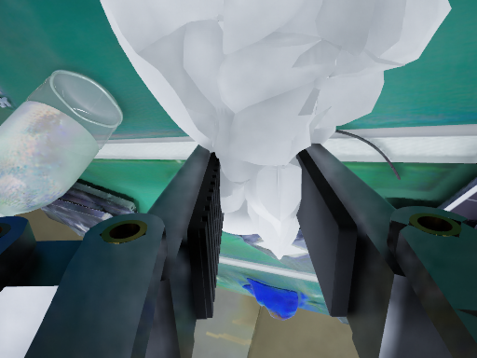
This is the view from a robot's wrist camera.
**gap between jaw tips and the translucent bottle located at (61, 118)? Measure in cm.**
27

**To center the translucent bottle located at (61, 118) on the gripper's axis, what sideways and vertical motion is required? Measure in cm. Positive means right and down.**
[-18, 2]

